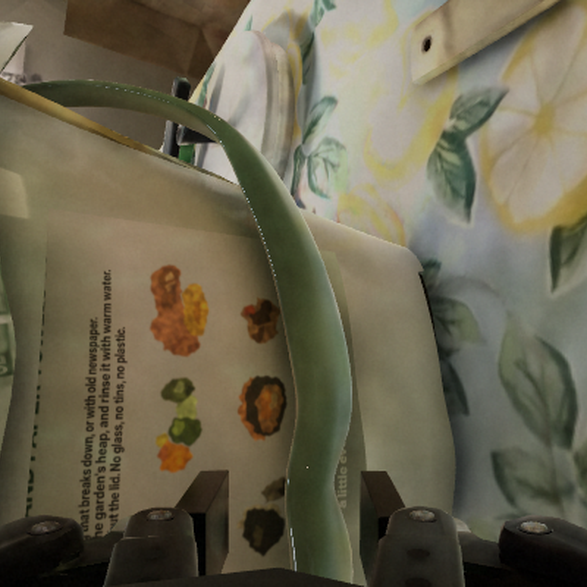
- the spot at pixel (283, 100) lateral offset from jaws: Left by 1 cm.
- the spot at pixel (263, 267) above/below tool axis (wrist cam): Up by 7 cm.
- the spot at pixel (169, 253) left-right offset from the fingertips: Left by 4 cm.
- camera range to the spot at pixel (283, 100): 41 cm.
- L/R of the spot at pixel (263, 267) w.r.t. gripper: Left.
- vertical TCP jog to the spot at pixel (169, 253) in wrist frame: Up by 7 cm.
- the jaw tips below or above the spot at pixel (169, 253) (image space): Below.
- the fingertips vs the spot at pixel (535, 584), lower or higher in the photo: Higher.
